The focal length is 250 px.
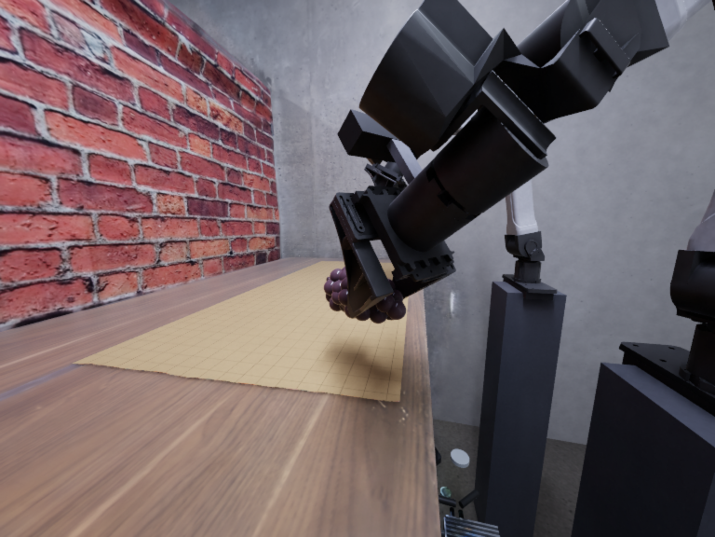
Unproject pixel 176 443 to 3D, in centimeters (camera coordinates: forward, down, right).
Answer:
(22.0, 15.1, -15.7)

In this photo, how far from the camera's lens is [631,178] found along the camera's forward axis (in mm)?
1037

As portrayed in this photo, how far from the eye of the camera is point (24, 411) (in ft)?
0.850

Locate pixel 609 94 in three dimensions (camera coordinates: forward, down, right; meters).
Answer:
(1.017, -0.696, 1.010)

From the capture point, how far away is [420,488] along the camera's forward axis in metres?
0.181

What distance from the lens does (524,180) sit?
0.162 m

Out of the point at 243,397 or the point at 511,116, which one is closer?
the point at 511,116

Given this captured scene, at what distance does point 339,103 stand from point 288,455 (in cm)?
145.2

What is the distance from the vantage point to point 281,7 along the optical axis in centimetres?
127.4

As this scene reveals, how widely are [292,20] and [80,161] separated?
4.153 ft

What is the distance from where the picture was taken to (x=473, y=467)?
1.110m

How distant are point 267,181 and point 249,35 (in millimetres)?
809

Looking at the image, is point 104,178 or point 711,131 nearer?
point 104,178

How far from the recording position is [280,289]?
2.382 ft

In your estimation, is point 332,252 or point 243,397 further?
point 332,252

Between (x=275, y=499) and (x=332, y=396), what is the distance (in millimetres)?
109

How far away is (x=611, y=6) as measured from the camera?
0.133 metres
